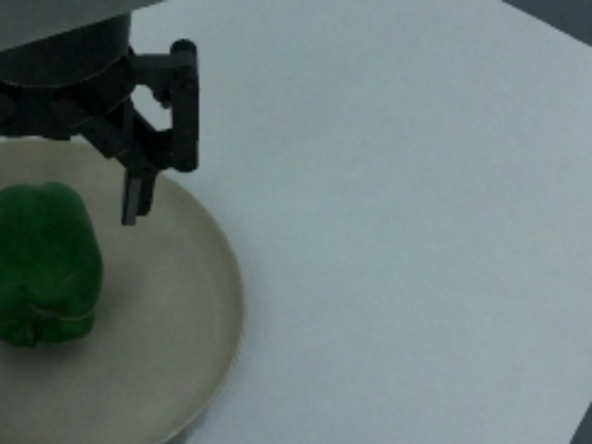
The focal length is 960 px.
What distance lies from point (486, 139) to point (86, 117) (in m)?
0.38

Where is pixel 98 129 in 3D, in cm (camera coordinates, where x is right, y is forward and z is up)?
(-8.5, 41.0, 4.0)

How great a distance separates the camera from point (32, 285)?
472mm

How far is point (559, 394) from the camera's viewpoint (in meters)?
0.58

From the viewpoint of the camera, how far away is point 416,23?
779 millimetres

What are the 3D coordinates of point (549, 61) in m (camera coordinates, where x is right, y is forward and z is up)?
(0.195, 0.782, 0.125)

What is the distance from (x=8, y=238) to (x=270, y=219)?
189 mm

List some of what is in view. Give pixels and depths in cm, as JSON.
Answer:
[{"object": "green pepper", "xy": [20, 294], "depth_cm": 47.2}]

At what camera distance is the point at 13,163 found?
58.0 centimetres

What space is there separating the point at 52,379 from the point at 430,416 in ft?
0.70

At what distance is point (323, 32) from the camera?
29.47 inches

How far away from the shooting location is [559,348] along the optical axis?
604mm

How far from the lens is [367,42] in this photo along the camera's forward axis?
0.75 meters

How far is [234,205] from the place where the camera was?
2.033 feet
